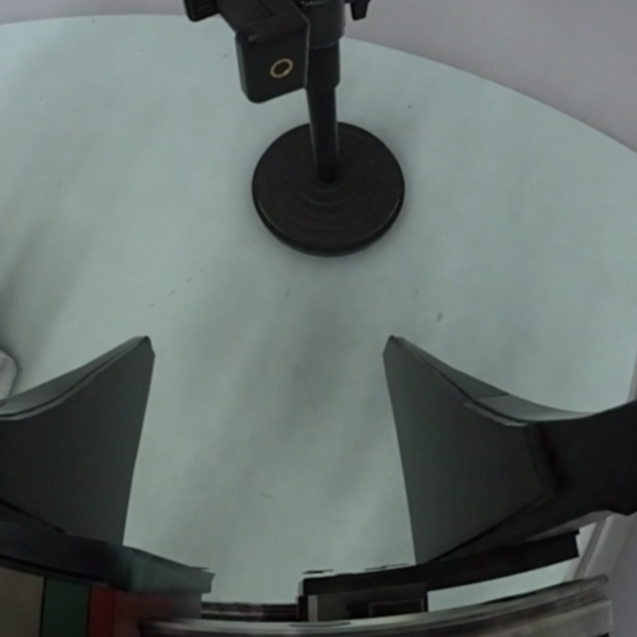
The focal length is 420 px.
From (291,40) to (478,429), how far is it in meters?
0.126

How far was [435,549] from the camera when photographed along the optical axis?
0.326 ft

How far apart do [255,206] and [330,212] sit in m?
0.056

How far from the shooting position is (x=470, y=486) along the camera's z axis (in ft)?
0.270

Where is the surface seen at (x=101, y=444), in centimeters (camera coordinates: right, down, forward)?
(-5.7, 3.4, 9.9)

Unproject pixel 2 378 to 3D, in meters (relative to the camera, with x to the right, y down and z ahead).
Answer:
(-0.257, 0.048, 0.276)

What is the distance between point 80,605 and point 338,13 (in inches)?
7.60

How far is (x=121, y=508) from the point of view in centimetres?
10.9

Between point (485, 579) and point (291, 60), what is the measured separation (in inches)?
6.21

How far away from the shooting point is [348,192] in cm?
28.5

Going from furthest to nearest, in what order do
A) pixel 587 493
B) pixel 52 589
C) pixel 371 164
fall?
pixel 371 164, pixel 587 493, pixel 52 589

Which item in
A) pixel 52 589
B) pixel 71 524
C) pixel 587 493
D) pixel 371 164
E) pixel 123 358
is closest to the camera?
pixel 52 589

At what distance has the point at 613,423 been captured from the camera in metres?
0.046

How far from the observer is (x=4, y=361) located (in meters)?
0.277

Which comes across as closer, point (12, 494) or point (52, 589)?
point (52, 589)

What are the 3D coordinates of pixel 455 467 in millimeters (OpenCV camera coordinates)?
(32, 34, 91)

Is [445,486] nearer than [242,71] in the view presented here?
Yes

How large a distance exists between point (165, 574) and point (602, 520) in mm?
368

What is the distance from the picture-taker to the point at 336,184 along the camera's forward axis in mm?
286

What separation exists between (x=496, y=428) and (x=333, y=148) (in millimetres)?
217

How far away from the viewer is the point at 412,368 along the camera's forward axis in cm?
12.3

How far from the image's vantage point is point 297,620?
0.088 meters

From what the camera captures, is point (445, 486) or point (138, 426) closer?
point (445, 486)
